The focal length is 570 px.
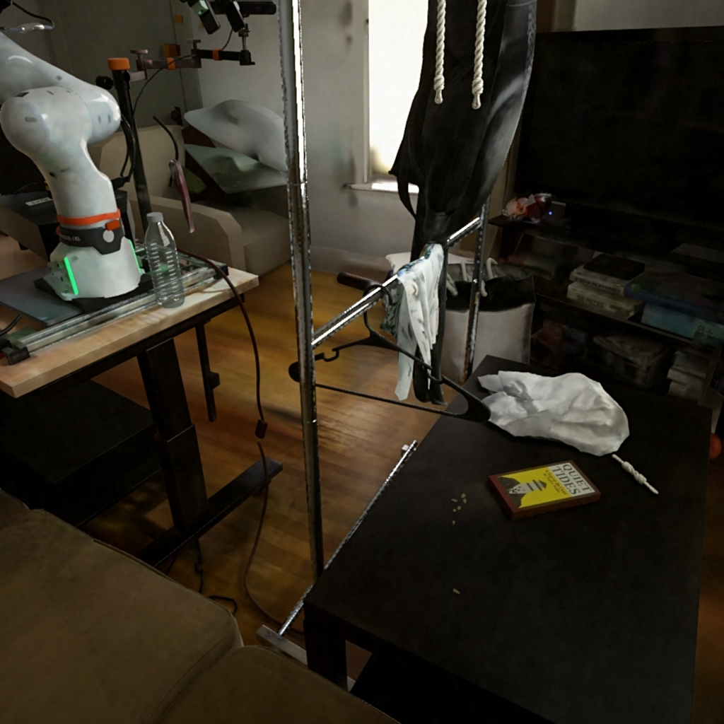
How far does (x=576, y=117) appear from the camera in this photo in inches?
84.81

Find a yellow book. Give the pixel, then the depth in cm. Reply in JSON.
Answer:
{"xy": [534, 499], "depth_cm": 109.9}

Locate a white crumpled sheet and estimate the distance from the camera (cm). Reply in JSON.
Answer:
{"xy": [514, 394], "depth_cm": 140.7}

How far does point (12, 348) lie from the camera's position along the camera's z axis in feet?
3.476

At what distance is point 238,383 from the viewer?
7.654ft

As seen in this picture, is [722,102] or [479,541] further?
[722,102]

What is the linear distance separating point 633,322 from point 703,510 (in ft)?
3.996

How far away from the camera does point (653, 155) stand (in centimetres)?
199.1

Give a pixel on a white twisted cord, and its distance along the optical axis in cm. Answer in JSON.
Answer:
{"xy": [478, 55], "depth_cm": 82.9}

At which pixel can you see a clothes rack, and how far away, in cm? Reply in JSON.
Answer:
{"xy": [291, 47], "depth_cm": 60.4}

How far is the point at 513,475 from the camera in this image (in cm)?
115.7

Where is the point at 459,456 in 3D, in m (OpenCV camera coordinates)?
(0.212, 0.204, 1.241)

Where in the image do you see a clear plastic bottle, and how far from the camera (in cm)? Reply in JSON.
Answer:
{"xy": [155, 238], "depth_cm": 115.7}

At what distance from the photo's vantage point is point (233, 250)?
278.4 cm

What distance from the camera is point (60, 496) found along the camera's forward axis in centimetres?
154.6

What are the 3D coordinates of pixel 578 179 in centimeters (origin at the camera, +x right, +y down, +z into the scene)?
(84.3, -71.1, 223.2)

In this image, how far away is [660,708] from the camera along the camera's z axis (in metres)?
0.784

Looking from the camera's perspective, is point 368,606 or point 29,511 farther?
point 29,511

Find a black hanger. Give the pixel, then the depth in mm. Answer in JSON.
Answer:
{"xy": [479, 411], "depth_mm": 982}

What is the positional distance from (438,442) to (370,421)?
83.6 cm

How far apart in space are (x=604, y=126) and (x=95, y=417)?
2014 millimetres

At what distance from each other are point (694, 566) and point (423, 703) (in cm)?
52.9
